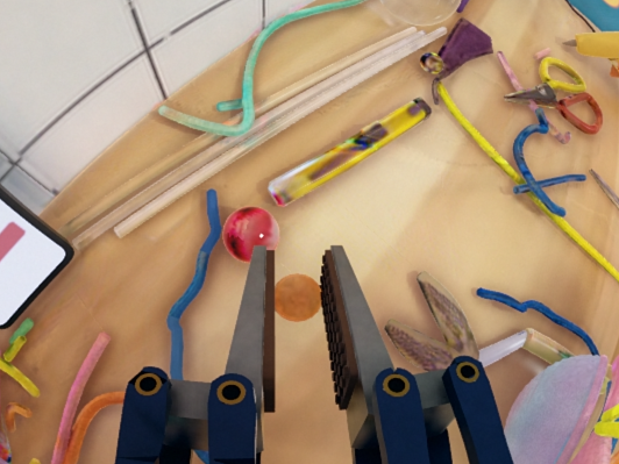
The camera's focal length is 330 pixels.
In the left-right direction, how far is the mint green pipe cleaner at (171, 112) from the fingers? Reply in plain English. Estimate: 7.4 cm left.
How far to go forward till I'm level with the mint green pipe cleaner at (171, 112)? Reply in plain English. Something like 10.7 cm.
Please tell me the depth of the wavy blue strand at (495, 297) as seen from the camera. Reply in plain English. Its depth is about 16.2 cm.
gripper has to go left to reach the glue stick at (192, 148)? yes
how much further does the gripper need to advance to be level with the glue stick at (192, 148)
Reply in plain English. Approximately 9.4 cm.
How far is the glue stick at (192, 148) displaced vertically from the end effector's aim, in the end effector frame? Reply in plain English. Roughly 1.8 cm up.
